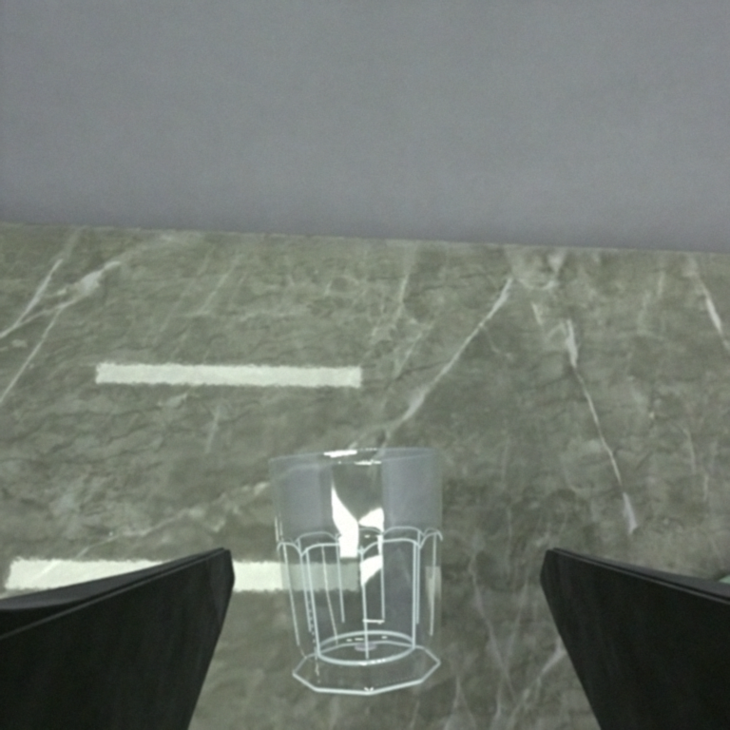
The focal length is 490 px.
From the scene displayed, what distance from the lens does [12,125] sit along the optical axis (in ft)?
0.85

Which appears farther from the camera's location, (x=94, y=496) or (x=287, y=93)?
(x=94, y=496)

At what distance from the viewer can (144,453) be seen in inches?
10.86

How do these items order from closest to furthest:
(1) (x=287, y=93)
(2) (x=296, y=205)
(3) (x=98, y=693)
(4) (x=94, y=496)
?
(3) (x=98, y=693)
(1) (x=287, y=93)
(4) (x=94, y=496)
(2) (x=296, y=205)

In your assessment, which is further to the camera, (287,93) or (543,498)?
(543,498)

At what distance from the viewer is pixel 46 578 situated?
25.1 cm

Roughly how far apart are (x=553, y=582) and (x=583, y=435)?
0.621 feet

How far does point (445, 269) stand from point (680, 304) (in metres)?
0.15

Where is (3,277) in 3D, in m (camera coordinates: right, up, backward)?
(-0.235, 0.057, -0.317)

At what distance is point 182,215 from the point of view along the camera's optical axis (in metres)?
0.32

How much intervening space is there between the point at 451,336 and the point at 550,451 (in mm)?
90

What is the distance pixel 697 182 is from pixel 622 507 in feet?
0.62

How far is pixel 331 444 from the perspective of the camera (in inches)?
11.03

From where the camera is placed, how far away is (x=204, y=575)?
4.03 inches

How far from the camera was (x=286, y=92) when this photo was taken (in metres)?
0.23

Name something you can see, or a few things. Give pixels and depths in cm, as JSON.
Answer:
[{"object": "clear glass", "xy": [389, 496], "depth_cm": 19.4}]

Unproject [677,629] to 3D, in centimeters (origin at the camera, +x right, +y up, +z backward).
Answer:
(4.6, -3.9, -7.2)

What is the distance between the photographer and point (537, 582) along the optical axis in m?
0.26
